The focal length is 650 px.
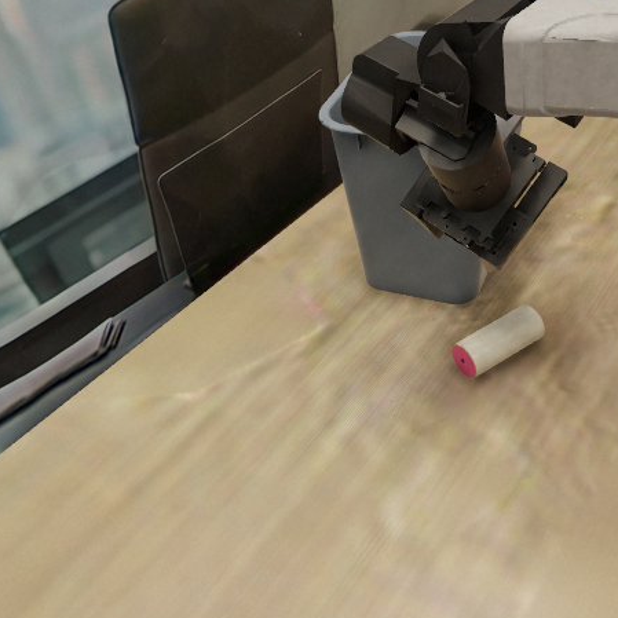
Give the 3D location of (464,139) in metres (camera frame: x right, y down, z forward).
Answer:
(0.107, -0.116, 0.446)

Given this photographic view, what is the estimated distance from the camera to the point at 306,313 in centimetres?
83.2

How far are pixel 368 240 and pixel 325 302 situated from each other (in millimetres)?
109

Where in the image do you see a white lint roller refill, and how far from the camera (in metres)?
(527, 326), 0.704 metres

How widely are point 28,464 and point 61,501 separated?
0.074 metres

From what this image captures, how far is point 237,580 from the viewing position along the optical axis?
59.0cm

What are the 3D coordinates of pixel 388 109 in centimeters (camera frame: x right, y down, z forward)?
(5.9, -14.5, 47.6)

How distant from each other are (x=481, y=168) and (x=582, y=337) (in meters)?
0.355

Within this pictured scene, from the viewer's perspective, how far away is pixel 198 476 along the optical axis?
679 mm

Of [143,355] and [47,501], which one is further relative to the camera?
[143,355]

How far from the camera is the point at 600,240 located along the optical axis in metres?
0.841

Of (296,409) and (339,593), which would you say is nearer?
(339,593)

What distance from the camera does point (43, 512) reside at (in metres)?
0.680

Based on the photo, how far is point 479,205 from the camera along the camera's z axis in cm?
52.9

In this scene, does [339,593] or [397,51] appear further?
[339,593]

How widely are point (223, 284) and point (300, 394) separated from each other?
23.6cm

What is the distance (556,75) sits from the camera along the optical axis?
36.3 cm

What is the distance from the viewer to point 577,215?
885 millimetres
